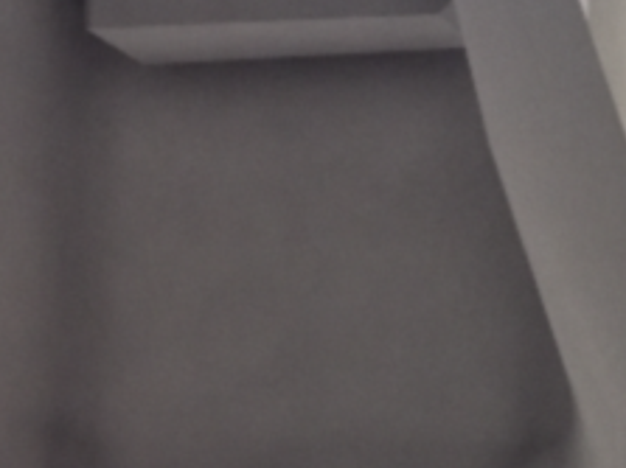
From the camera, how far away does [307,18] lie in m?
0.069

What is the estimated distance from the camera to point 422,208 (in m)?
0.073

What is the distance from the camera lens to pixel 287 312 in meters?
0.075

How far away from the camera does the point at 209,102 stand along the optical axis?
7.8cm

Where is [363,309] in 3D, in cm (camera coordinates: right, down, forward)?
(0.3, 0.5, 7.3)

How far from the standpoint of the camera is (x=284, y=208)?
0.076 metres

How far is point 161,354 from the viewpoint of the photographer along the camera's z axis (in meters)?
0.077

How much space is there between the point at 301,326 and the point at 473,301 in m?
0.011

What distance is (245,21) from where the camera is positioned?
0.229 ft

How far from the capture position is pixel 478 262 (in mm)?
71

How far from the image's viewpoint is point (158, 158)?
0.258 ft

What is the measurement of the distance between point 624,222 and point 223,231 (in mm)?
58

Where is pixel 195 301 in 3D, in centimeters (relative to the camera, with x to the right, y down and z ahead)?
(-0.7, 0.4, 7.7)

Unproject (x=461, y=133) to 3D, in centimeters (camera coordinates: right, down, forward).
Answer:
(0.9, -0.6, 7.3)
